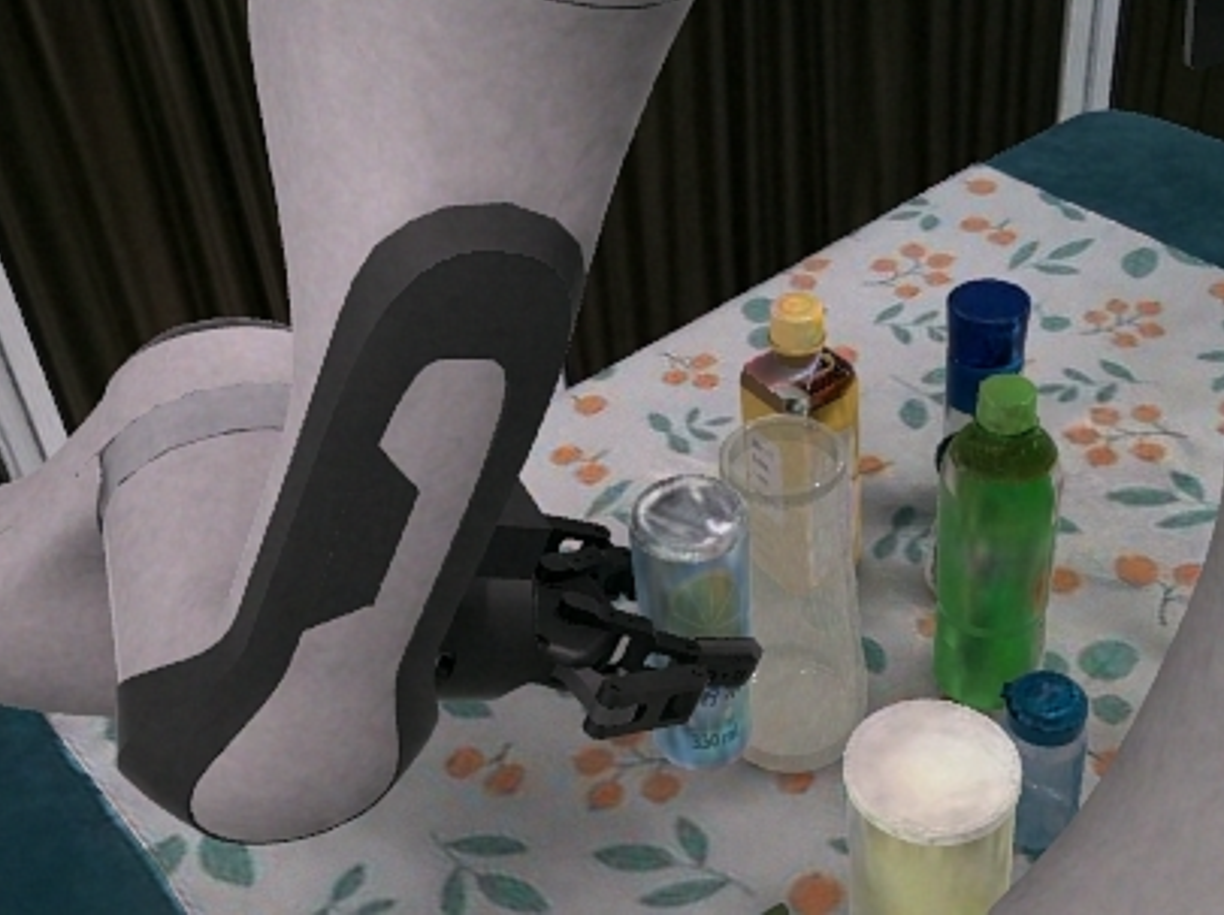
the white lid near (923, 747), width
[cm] 7.9 centimeters
